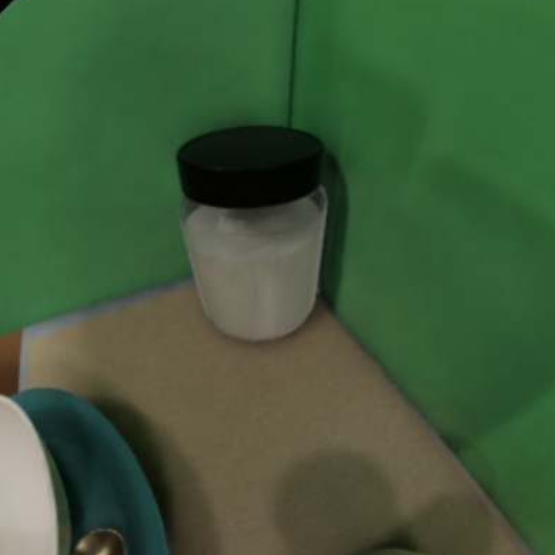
<question>The surface at x=464, y=268 or the surface at x=36, y=268: which one is farther away from the camera?</question>
<answer>the surface at x=36, y=268</answer>
<question>Tell me whether the surface at x=518, y=121 is closer to the camera than the surface at x=211, y=50. True or false?</question>
<answer>true</answer>
<question>What's the camera's distance to the surface at x=29, y=294? Give it in cm.</question>
<answer>roughly 24.3 cm</answer>
<question>From where this photo was taken, how far away is the surface at x=169, y=491? Give it in cm.</question>
<answer>roughly 15.7 cm</answer>
<question>Please compute the straight-line distance between the surface at x=518, y=121 and the surface at x=29, y=294. Give it in cm.</question>
<answer>roughly 43.9 cm</answer>
